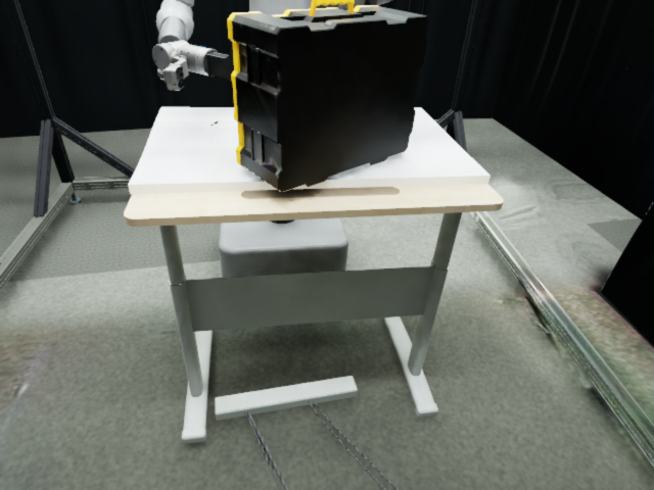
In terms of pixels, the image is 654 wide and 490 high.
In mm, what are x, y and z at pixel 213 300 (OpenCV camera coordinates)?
(-294, 144, 1157)

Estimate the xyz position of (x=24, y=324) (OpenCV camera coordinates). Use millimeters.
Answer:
(-1089, 285, 1610)

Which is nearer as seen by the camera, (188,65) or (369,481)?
(188,65)

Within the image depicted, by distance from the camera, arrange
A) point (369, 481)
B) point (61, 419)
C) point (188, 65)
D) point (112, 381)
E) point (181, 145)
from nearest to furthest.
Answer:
point (188, 65)
point (181, 145)
point (369, 481)
point (61, 419)
point (112, 381)

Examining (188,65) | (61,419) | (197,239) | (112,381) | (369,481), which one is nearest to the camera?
(188,65)

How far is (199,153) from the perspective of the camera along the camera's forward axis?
1.055m

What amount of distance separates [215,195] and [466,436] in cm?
100.5

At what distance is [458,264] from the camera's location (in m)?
2.001

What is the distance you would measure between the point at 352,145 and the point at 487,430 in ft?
3.135

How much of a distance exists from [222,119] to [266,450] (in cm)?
92.9

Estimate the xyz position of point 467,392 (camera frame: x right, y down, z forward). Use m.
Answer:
(0.454, 0.477, 1.447)

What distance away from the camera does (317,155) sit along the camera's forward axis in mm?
915

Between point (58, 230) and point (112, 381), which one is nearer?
point (112, 381)

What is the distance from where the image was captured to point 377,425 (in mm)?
1339

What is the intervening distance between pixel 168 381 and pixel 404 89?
1.127 metres

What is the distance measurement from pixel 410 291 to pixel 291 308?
332mm

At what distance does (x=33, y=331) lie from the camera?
1.584m

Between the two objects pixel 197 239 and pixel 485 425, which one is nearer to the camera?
pixel 485 425

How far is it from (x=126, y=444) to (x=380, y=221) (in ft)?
4.866

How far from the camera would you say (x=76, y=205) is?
7.471 feet

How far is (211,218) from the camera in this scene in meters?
0.875

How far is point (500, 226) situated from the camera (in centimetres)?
228.1

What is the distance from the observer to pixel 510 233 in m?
2.230
